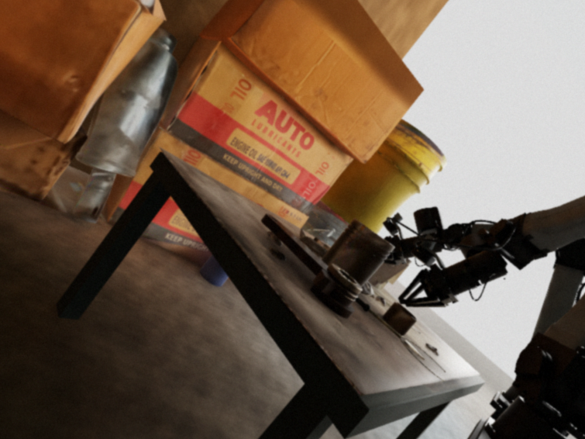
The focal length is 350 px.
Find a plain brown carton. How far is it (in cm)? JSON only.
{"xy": [276, 21], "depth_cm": 103.0}
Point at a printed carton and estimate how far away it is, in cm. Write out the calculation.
Pixel: (221, 122)
Edge pixels: (222, 164), (279, 93)
Size in pixels = √((279 − 222)² + (164 − 93)²) = 91 px
Physical size ≈ 33.0 cm
Distance = focal length × physical size ÷ size in pixels = 350 × 33.0 ÷ 91 = 126.9 cm
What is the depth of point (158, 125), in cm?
122.2
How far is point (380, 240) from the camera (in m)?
0.78
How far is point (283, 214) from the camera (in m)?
1.51
